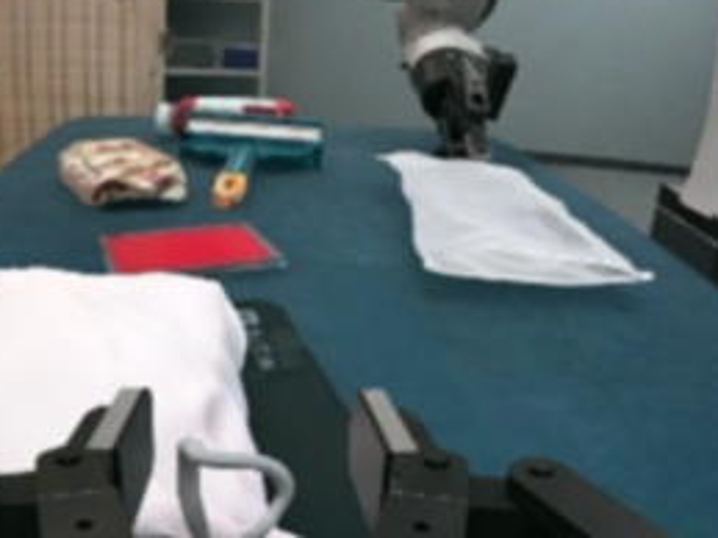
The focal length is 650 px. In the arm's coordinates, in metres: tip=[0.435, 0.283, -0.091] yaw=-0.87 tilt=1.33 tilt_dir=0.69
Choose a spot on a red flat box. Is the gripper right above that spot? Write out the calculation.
Red flat box: pixel (159, 250)
Where the gripper would land: (251, 453)
Error right in the picture ~ -0.066 m
Error up in the picture ~ 0.324 m
Picture right, in the arm's axes = (cos(yaw), sin(yaw)) = (cos(-0.87), sin(-0.87)) = (0.645, -0.764)
Picture up, in the arm's axes = (-sin(yaw), cos(yaw)) = (0.764, 0.645)
Move = error right * picture right + error up * picture up = -0.066 * (0.645, -0.764) + 0.324 * (0.764, 0.645) = (0.205, 0.259) m
Goal = tip + move = (0.435, 0.283) + (0.205, 0.259) = (0.640, 0.542) m
Distance to move = sqrt(0.205**2 + 0.259**2) = 0.330 m
Lined up (within 0.02 m)? 0.330 >= 0.02, so no
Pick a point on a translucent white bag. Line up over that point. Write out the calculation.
Translucent white bag: pixel (494, 223)
Where the gripper would land: (251, 453)
Error right in the picture ~ 0.186 m
Error up in the picture ~ 0.322 m
Picture right, in the arm's axes = (cos(yaw), sin(yaw)) = (cos(-0.87), sin(-0.87)) = (0.645, -0.764)
Picture up, in the arm's axes = (-sin(yaw), cos(yaw)) = (0.764, 0.645)
Move = error right * picture right + error up * picture up = 0.186 * (0.645, -0.764) + 0.322 * (0.764, 0.645) = (0.366, 0.066) m
Goal = tip + move = (0.435, 0.283) + (0.366, 0.066) = (0.801, 0.349) m
Distance to move = sqrt(0.366**2 + 0.066**2) = 0.372 m
Lined up before moving (within 0.02 m)? 0.372 >= 0.02, so no
